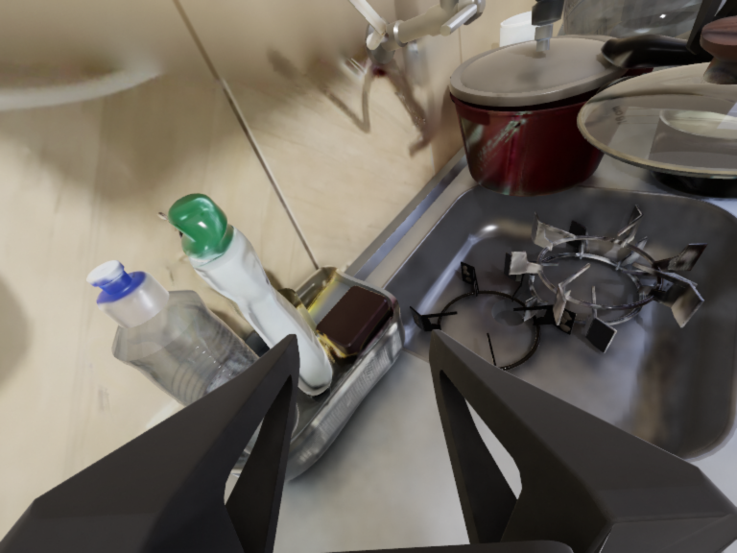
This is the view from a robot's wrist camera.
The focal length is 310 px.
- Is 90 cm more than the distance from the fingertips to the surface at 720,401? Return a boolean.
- True
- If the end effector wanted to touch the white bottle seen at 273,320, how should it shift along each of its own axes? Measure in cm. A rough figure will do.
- 7 cm to the left, then 7 cm down, then 11 cm forward.
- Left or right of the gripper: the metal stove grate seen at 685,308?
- Right.
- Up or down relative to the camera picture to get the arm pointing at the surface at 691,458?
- Down.
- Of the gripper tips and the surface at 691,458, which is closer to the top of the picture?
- The gripper tips.
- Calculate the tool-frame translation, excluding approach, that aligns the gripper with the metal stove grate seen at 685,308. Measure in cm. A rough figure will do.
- 38 cm to the right, then 13 cm down.
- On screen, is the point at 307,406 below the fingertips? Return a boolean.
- True.
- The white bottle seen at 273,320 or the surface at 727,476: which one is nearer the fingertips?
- The white bottle seen at 273,320.
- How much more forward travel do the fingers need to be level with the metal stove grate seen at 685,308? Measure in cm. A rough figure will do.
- Around 19 cm.
